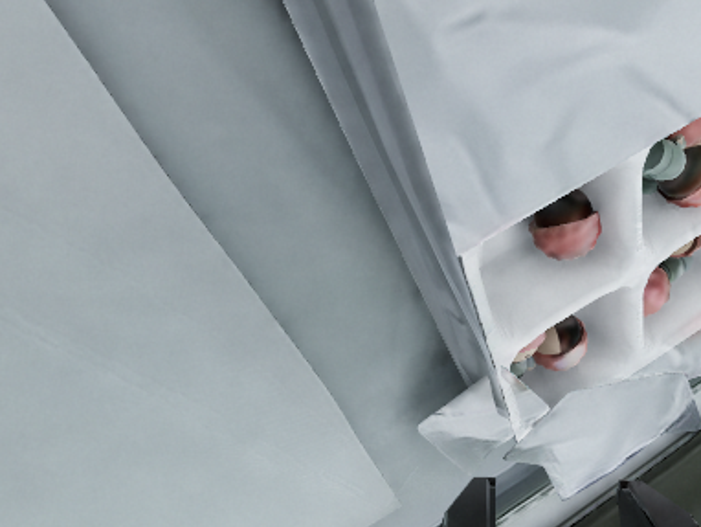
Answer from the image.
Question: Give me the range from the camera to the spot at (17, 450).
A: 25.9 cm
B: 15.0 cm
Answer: B

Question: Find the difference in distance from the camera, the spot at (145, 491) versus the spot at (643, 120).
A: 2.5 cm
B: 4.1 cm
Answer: B

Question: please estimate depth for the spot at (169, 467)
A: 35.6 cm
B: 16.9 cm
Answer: B

